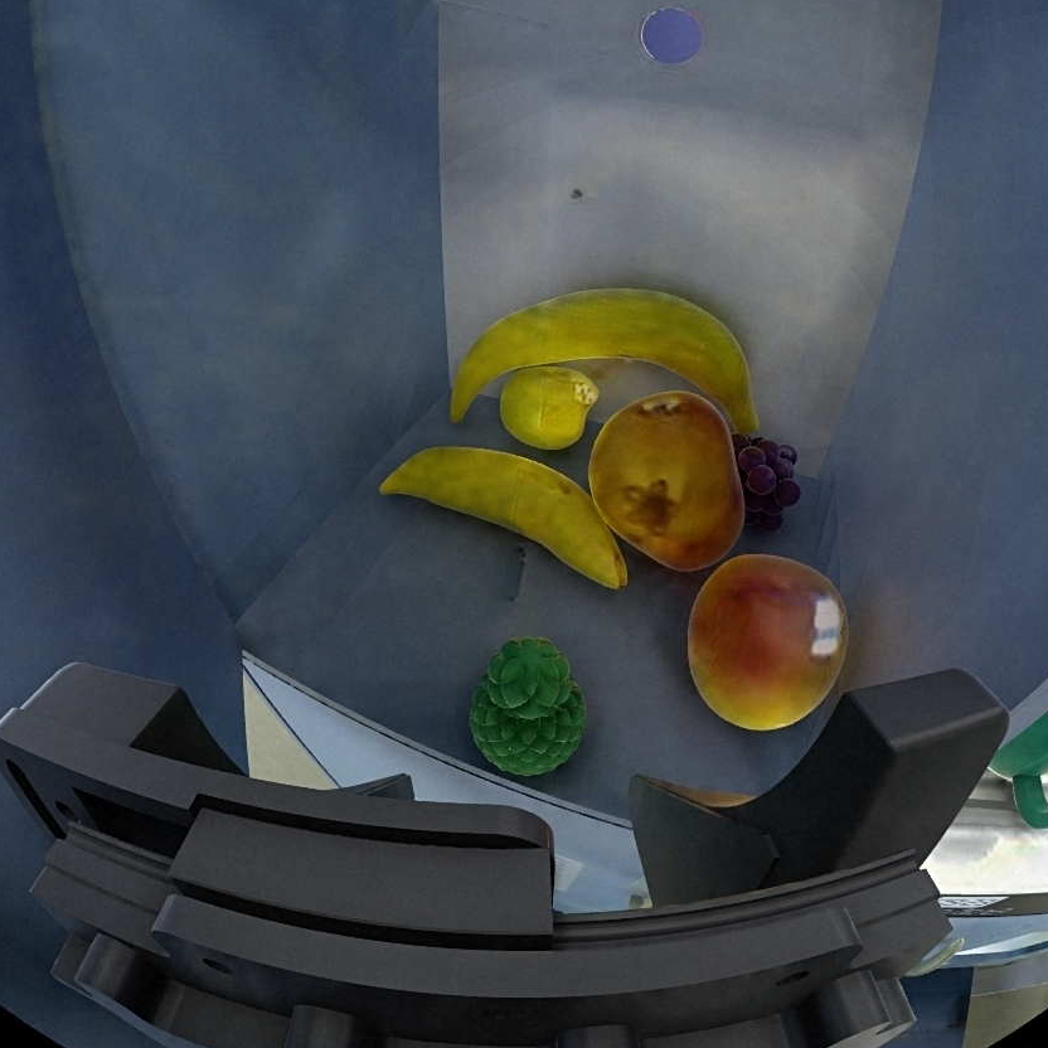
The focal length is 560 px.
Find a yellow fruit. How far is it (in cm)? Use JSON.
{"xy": [578, 544], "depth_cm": 24.4}
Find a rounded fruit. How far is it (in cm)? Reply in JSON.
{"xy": [677, 504], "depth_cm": 22.6}
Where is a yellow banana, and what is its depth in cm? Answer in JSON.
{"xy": [689, 354], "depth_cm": 27.6}
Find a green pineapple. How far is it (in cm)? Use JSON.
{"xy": [524, 679], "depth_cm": 15.4}
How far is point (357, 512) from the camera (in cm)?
29.6
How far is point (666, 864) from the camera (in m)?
0.10
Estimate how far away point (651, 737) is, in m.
0.20
